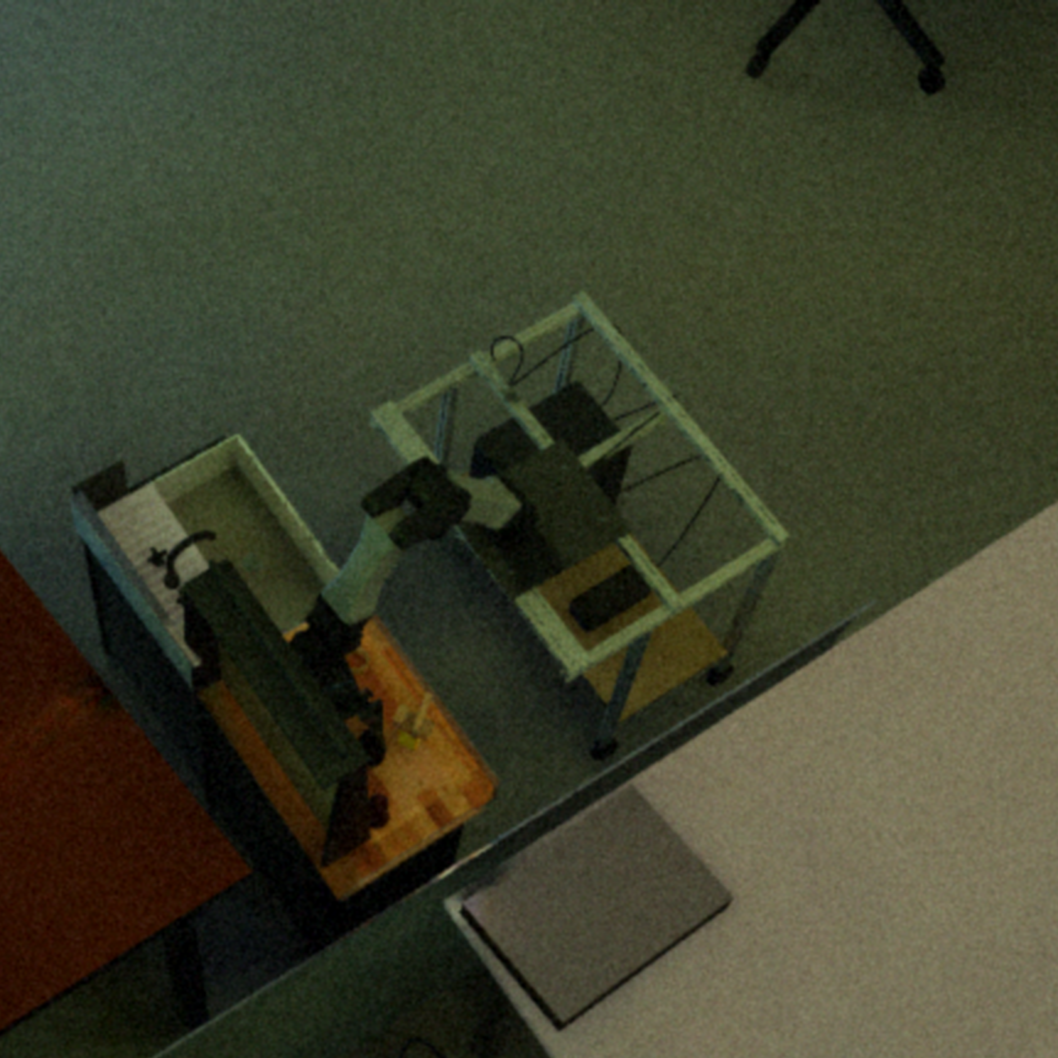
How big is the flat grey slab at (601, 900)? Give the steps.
Real size ≈ 30.6 cm
Edge pixels: (508, 969), (682, 841)
Size in pixels = √((682 - 508)² + (969 - 841)²) = 216 px
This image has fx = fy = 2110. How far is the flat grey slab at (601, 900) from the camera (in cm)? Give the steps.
Distance = focal length × real size / size in pixels = 2110 × 30.6 / 216 = 298.9 cm
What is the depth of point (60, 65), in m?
4.424
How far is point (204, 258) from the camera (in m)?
4.213
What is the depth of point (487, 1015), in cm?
327.0
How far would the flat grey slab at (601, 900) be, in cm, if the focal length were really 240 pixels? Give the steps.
Distance = focal length × real size / size in pixels = 240 × 30.6 / 216 = 34.0 cm
